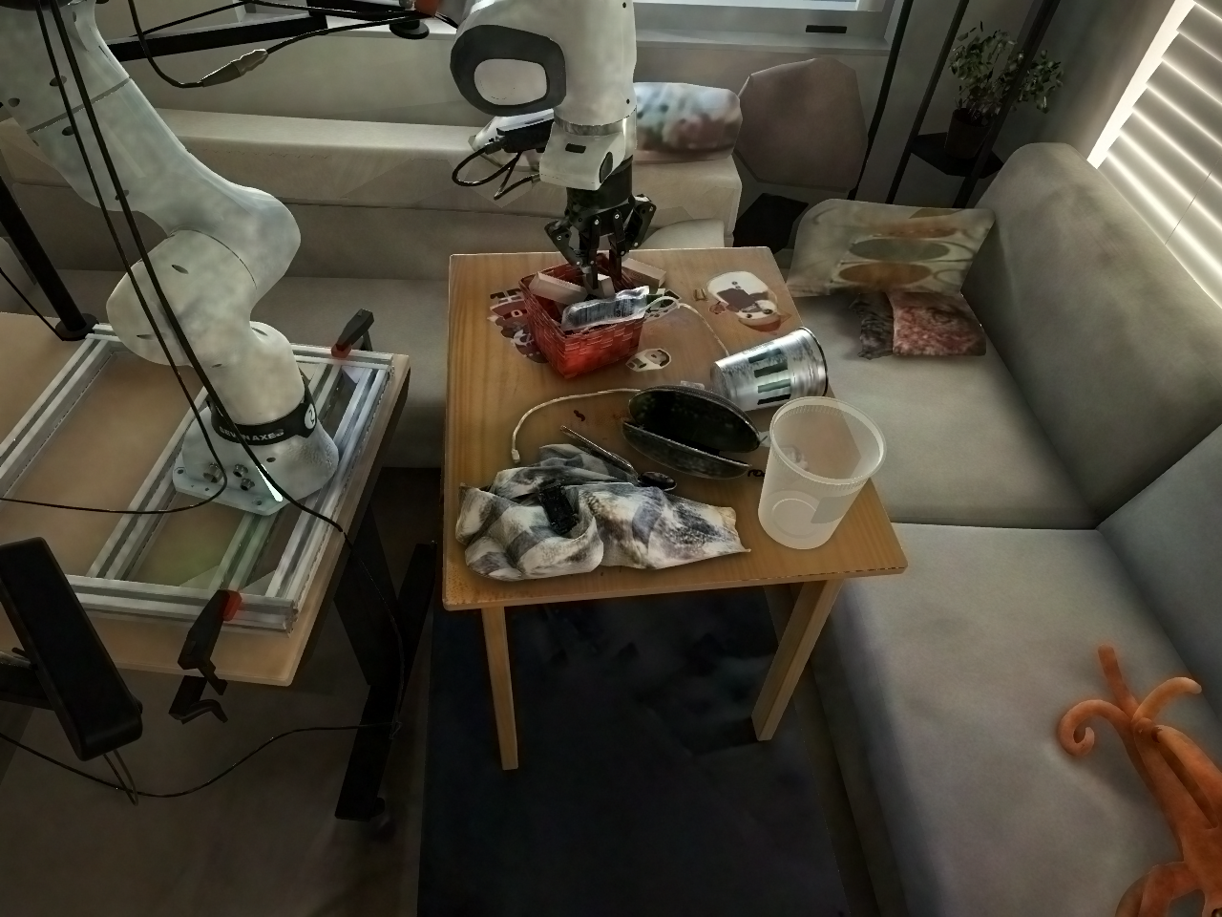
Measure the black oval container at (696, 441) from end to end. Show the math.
Actual span ≈ 15.7 cm
Endpoints: (628, 407), (750, 451)
Span in pixels = √((750 − 628)² + (451 − 407)²) = 130 px
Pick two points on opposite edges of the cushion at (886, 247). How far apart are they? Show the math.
Actual span ≈ 44.8 cm
Endpoints: (794, 247), (979, 247)
Span in pixels = 979 − 794 = 185 px
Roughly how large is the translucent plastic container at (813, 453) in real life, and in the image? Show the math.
Actual span ≈ 16.5 cm
Endpoints: (763, 529), (852, 406)
Span in pixels = √((852 − 763)² + (529 − 406)²) = 152 px
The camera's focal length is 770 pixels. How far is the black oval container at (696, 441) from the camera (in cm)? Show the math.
Distance from the camera = focal length × actual span / span in pixels = 770 × 15.7 / 130 = 93.0 cm
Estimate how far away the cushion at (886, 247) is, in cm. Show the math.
Distance from the camera = focal length × actual span / span in pixels = 770 × 44.8 / 185 = 186.5 cm
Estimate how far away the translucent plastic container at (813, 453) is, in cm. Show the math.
Distance from the camera = focal length × actual span / span in pixels = 770 × 16.5 / 152 = 83.6 cm
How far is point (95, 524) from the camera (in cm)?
108.6
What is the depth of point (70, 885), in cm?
140.6
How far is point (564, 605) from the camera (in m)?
1.39
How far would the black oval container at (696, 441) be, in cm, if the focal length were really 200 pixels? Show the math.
Distance from the camera = focal length × actual span / span in pixels = 200 × 15.7 / 130 = 24.2 cm
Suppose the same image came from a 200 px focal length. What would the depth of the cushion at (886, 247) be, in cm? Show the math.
Distance from the camera = focal length × actual span / span in pixels = 200 × 44.8 / 185 = 48.4 cm
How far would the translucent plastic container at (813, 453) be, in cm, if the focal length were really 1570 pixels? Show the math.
Distance from the camera = focal length × actual span / span in pixels = 1570 × 16.5 / 152 = 170.4 cm
